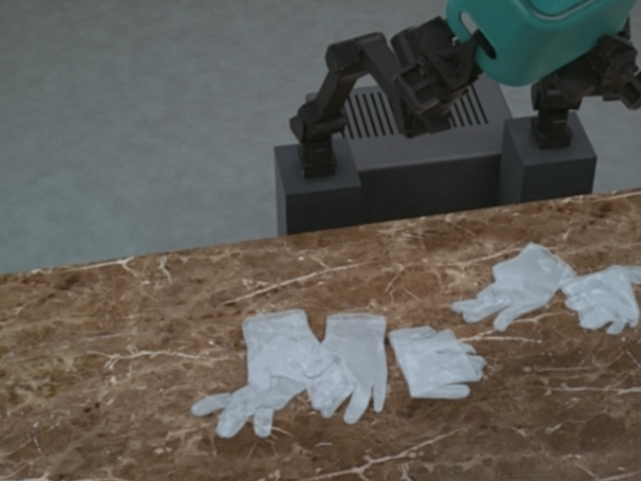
camera-to-spot at (451,219) distance - 2.66 metres
camera range to the white folded glove at (604,298) - 2.49 metres
the white overlapping glove at (271,354) to the spot at (576,454) dist - 0.50 metres
the white folded glove at (604,298) to the spot at (170,210) dist - 1.56 metres
range to the spot at (40,293) - 2.53 metres
more remote of the spot at (170,210) and the spot at (576,454) - the spot at (170,210)
measured depth of the white overlapping glove at (271,354) - 2.40 metres
